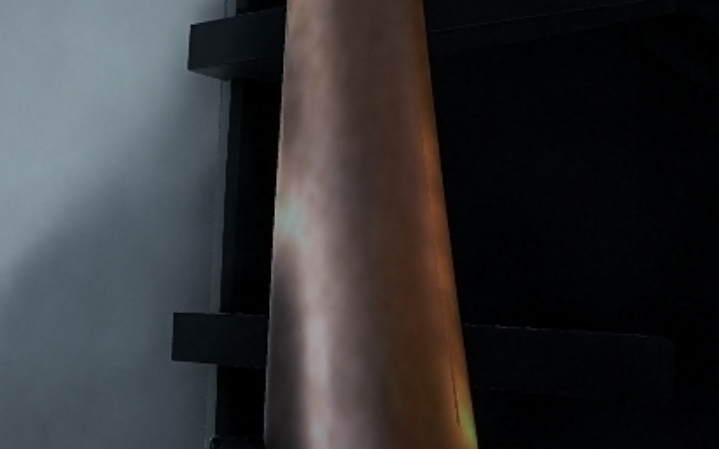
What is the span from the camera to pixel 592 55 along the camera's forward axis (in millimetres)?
182

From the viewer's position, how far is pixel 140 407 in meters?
0.212

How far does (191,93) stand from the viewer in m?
0.215

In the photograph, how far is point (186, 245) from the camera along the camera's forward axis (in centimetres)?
21.0

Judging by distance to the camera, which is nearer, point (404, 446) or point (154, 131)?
point (404, 446)

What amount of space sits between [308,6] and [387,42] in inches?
0.47

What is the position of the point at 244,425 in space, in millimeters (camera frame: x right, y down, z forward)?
(-23, 41, 174)

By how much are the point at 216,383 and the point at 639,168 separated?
0.314ft

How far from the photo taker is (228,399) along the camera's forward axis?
0.171m

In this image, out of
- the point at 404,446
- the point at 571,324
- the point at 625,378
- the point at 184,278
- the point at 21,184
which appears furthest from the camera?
the point at 21,184

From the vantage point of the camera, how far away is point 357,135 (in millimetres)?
93

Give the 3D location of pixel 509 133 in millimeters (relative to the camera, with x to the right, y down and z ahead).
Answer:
(33, -20, 190)

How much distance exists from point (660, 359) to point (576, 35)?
3.46 inches

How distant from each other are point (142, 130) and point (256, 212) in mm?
59

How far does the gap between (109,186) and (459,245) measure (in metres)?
0.096

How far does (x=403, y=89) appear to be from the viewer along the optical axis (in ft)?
0.307

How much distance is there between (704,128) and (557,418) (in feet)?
0.214

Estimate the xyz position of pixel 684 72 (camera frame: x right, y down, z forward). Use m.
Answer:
(0.064, -0.030, 0.172)

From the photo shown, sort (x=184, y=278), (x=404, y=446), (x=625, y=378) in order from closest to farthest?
(x=404, y=446)
(x=625, y=378)
(x=184, y=278)

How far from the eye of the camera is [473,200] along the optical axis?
0.634 feet

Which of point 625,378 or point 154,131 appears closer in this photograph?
point 625,378

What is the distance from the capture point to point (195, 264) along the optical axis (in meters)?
0.208

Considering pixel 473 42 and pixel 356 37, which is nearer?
pixel 356 37
